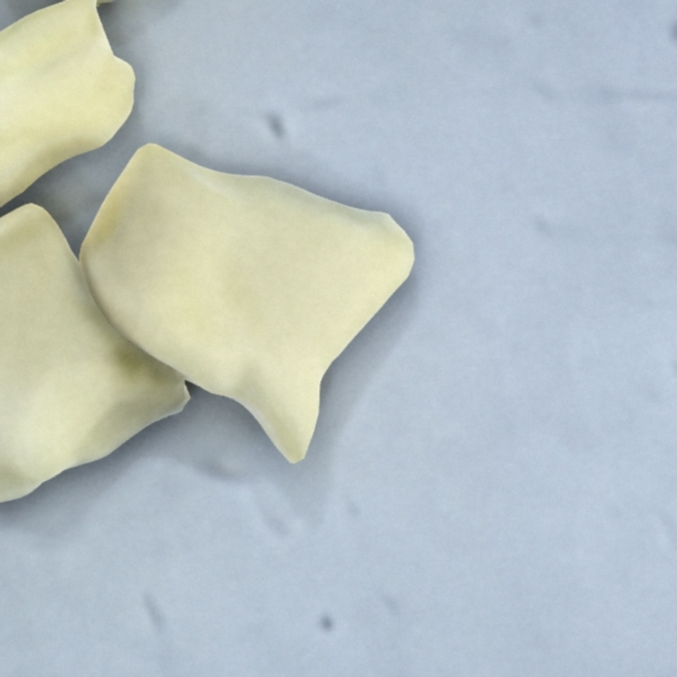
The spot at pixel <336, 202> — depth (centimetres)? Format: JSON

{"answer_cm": 62.2}

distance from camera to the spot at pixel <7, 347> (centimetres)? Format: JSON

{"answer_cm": 59.0}

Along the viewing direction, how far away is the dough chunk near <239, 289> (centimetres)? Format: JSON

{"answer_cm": 58.7}

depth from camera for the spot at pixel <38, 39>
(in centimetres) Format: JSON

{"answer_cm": 60.3}

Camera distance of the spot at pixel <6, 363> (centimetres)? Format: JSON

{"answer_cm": 58.8}

